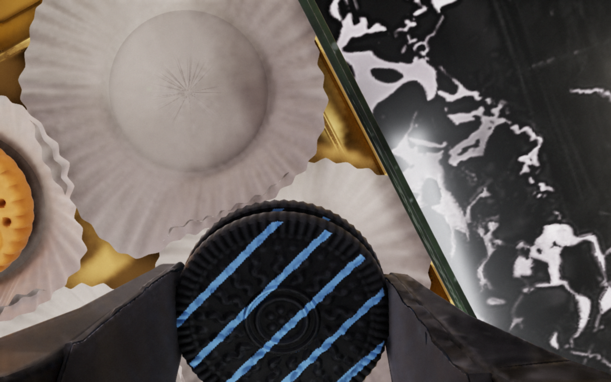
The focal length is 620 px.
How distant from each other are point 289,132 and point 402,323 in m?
0.092

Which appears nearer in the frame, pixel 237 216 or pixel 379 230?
pixel 237 216

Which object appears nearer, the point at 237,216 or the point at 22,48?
the point at 237,216

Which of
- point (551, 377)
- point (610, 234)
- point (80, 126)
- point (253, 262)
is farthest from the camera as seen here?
point (610, 234)

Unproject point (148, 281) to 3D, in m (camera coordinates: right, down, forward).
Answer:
(-0.030, 0.017, 0.119)

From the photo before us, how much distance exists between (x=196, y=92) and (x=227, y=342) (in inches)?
3.84

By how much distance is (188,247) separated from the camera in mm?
198

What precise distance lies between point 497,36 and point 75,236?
14.8 cm

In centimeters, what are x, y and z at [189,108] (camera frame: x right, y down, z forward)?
(-3.8, -2.7, 20.5)

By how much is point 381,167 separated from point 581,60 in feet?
0.246

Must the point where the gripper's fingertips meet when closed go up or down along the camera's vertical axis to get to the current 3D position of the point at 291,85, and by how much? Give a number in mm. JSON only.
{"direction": "up", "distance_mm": 49}

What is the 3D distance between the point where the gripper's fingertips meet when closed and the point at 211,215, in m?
0.054

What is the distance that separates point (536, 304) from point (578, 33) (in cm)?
9.4

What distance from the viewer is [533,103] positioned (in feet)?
0.685

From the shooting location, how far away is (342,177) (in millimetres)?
194

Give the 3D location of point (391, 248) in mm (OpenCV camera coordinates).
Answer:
(28, 19, 203)

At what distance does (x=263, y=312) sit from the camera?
0.132 m

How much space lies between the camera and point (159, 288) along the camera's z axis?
119 millimetres

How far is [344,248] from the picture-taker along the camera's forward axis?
127mm

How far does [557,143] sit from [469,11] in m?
0.053

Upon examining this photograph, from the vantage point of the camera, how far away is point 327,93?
0.205 m

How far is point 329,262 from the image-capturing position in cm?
12.9

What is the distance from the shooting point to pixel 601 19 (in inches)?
8.04

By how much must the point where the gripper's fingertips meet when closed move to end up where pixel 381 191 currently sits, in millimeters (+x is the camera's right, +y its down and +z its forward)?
(29, -16, 60)

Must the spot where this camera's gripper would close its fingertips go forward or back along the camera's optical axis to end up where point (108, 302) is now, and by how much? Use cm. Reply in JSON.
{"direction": "back", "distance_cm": 3.3}

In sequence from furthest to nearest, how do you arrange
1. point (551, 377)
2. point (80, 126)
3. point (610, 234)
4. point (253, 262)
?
point (610, 234), point (80, 126), point (253, 262), point (551, 377)
